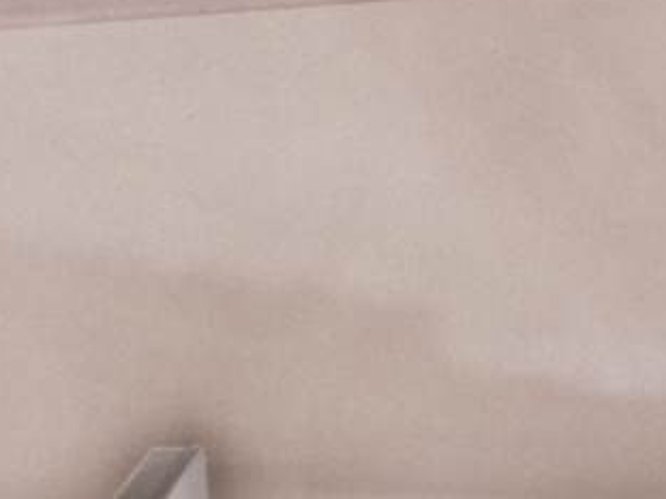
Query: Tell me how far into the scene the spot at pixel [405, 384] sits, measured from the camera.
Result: Looks like 0.163 m.
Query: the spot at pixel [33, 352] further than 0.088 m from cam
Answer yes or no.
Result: yes
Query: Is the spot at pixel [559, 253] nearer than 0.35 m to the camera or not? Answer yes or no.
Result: yes
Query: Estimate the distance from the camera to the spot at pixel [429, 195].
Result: About 0.157 m from the camera.
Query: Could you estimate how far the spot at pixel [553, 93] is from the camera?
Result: 0.152 m.
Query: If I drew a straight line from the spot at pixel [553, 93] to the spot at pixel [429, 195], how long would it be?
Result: The distance is about 0.023 m.
